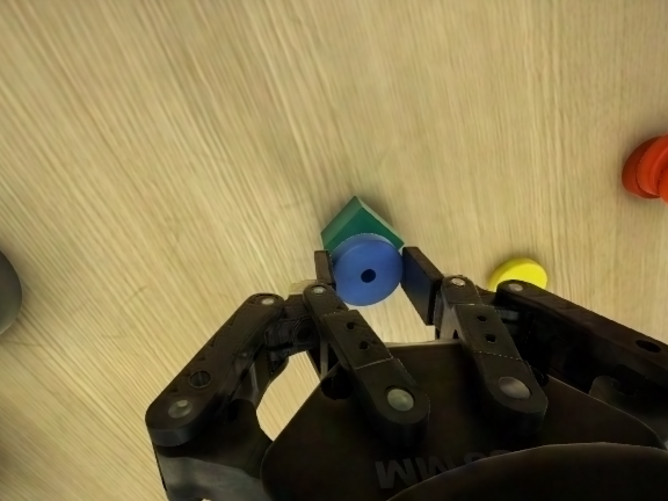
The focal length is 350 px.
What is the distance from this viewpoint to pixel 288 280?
0.750 feet

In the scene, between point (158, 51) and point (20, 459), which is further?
point (20, 459)

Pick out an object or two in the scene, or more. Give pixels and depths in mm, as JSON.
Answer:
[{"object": "red disc", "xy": [645, 173], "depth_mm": 207}, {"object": "blue disc", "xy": [379, 273], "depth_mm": 170}]

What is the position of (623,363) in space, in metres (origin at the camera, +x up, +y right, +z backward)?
(-0.030, 0.077, -0.097)

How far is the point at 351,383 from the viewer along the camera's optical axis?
85mm

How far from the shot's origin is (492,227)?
230mm

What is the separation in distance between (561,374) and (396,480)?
7.7cm

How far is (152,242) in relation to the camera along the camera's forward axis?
20.7 centimetres

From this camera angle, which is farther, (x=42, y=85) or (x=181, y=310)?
(x=181, y=310)

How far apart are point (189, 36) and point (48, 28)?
2.54 inches

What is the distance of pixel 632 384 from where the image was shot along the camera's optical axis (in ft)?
0.320

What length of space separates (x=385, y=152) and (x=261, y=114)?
0.236ft

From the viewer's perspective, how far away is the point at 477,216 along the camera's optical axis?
225 mm

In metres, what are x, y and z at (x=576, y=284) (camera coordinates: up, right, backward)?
(-0.024, 0.173, -0.258)

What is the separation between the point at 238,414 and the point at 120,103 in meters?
0.169

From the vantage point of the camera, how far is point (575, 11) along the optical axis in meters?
0.183

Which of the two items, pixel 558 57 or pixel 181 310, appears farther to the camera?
pixel 181 310

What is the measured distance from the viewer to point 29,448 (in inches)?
10.44
